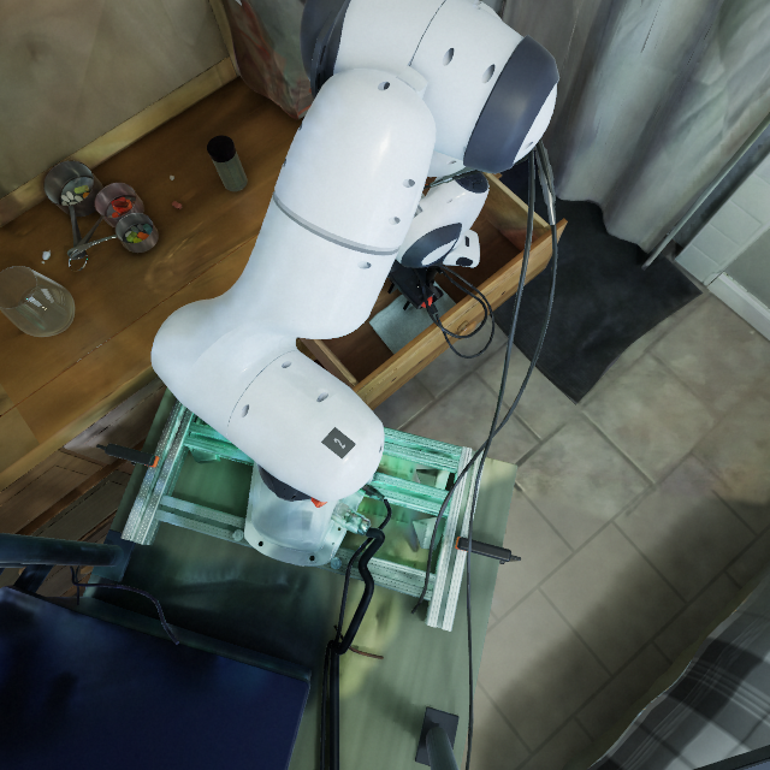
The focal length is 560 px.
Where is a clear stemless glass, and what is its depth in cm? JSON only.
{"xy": [40, 317], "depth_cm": 82.1}
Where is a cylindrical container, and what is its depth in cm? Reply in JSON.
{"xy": [235, 172], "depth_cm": 93.0}
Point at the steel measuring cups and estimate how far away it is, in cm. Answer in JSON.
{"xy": [96, 197], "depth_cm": 93.9}
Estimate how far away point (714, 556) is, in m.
1.583
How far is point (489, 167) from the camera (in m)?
0.462
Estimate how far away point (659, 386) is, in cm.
174.3
